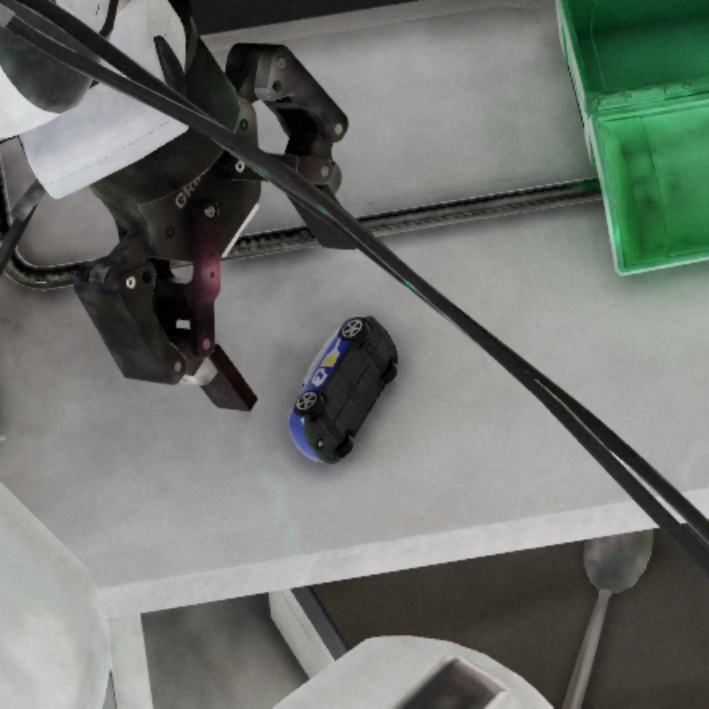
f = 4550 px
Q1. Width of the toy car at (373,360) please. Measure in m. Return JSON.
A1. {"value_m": 0.03}

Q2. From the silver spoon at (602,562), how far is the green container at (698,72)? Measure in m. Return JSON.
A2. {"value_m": 0.25}

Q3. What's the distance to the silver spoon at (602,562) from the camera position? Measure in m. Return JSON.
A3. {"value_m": 2.19}

